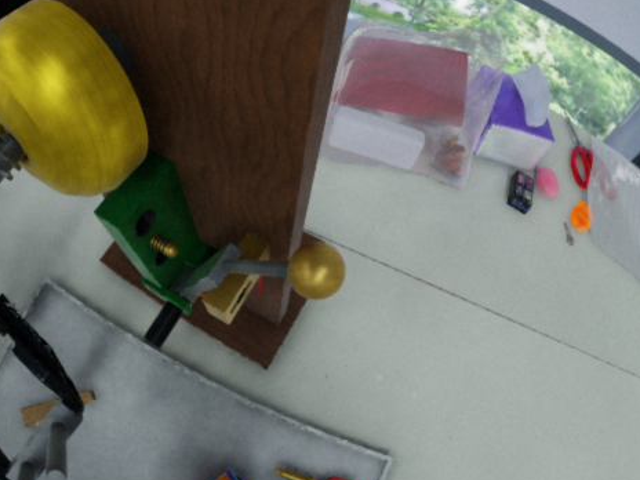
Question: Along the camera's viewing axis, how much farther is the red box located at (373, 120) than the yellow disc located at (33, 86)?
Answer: 0.304 meters

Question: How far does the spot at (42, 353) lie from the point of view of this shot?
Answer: 0.162 meters

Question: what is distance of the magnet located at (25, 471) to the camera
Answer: 0.125 meters

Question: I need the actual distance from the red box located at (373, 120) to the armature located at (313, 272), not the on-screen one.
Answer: 0.310 meters

